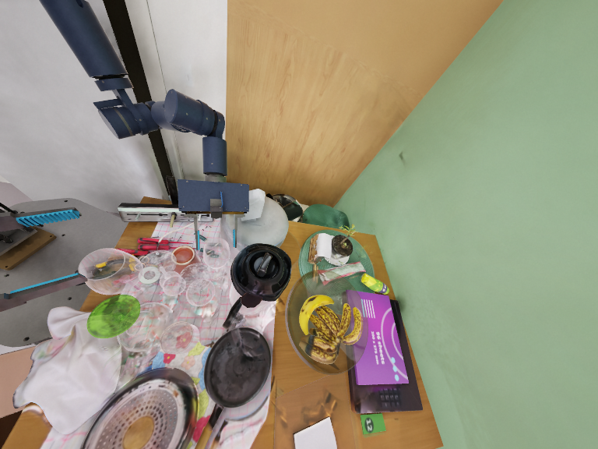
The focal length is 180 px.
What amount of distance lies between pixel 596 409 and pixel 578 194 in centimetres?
45.0

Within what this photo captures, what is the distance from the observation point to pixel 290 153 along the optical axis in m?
1.066

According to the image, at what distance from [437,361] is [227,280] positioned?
792 millimetres

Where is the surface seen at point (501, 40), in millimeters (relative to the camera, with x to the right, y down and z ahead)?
(673, -609, 596)

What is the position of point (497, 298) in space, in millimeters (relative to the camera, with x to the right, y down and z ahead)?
(572, 213, 518)

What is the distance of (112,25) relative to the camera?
1.789 feet

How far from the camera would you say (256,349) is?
519 millimetres

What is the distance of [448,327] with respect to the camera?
62.0 centimetres

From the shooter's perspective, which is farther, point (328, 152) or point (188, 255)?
point (328, 152)

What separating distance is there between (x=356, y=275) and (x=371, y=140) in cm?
75.3

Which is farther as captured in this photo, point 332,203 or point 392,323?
point 332,203

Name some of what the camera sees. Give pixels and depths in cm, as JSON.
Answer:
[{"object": "colourful printed cloth", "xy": [163, 359], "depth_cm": 46.5}, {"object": "dark pan", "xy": [241, 362], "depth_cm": 49.3}, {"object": "crumpled white towel", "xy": [69, 375], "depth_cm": 38.4}, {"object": "clear stem glass", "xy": [155, 263], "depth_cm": 39.7}]

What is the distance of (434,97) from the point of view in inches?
31.29

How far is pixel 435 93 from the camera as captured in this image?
790 millimetres

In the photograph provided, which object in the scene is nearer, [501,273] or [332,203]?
[501,273]

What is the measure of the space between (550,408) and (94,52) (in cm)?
133.1

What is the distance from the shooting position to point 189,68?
718 millimetres

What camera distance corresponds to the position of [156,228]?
0.625m
